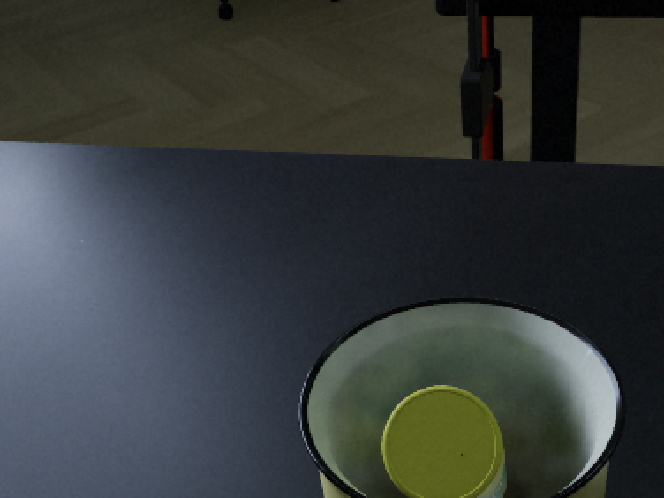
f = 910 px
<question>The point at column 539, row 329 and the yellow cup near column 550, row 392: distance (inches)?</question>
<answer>0.9 inches</answer>
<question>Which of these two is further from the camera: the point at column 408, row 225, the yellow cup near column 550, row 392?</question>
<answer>the point at column 408, row 225</answer>
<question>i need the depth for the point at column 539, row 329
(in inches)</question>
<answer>11.7 inches</answer>
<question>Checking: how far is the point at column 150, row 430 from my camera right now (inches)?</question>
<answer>15.7 inches</answer>
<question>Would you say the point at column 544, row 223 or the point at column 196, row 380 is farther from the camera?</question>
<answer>the point at column 544, row 223</answer>
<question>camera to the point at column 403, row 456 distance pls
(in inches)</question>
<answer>8.9 inches</answer>
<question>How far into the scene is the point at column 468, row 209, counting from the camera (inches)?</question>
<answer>20.3 inches</answer>
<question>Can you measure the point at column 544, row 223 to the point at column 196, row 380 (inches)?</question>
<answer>8.1 inches</answer>
